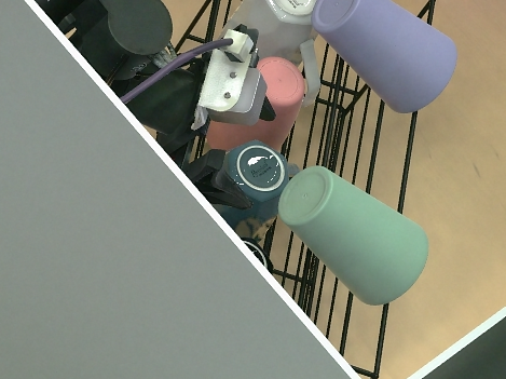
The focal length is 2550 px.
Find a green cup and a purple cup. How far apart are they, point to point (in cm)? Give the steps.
Green cup: at (360, 260), depth ≈ 228.1 cm
Purple cup: at (393, 54), depth ≈ 238.0 cm
Gap across the image ≈ 19.4 cm
Depth gap = 238.0 - 228.1 = 9.9 cm
Distance = √(gap across the image² + depth gap²) = √(19.4² + 9.9²) = 21.8 cm
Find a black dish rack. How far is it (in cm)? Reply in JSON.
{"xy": [342, 112], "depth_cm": 268.4}
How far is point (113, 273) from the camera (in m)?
1.573
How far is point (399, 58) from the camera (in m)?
2.384
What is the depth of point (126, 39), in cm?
202.9
